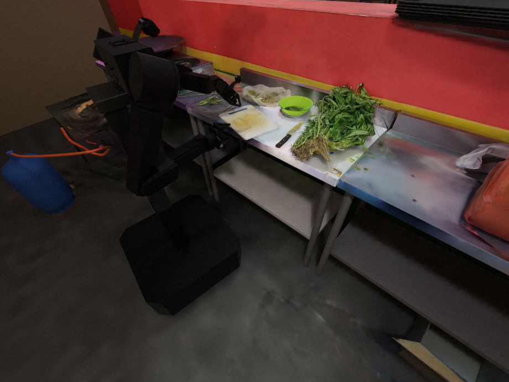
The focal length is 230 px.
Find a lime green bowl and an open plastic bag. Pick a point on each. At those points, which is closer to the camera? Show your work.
Lime green bowl: at (306, 106), depth ≈ 124.6 cm
Open plastic bag: at (259, 92), depth ≈ 138.8 cm
Comparison: 124.6 < 138.8
Closer to the camera: lime green bowl
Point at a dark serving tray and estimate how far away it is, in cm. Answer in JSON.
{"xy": [488, 3], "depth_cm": 79.4}
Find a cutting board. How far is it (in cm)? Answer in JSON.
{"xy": [251, 117], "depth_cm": 122.4}
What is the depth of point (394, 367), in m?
1.137
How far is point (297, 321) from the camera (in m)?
1.301
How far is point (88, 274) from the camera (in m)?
1.566
